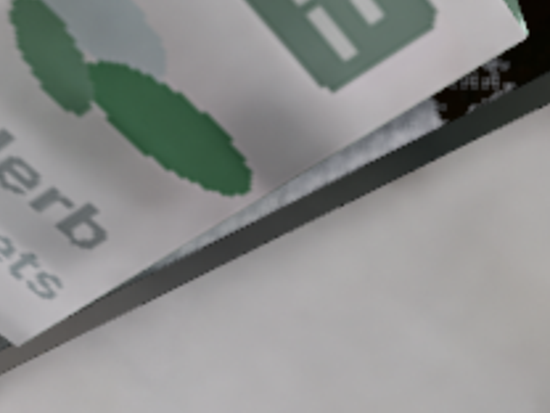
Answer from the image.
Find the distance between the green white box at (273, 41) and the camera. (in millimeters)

121 millimeters

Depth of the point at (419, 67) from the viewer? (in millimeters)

119 millimeters

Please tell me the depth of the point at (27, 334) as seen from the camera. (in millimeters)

173 millimeters

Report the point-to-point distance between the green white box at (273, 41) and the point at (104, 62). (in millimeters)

29 millimeters

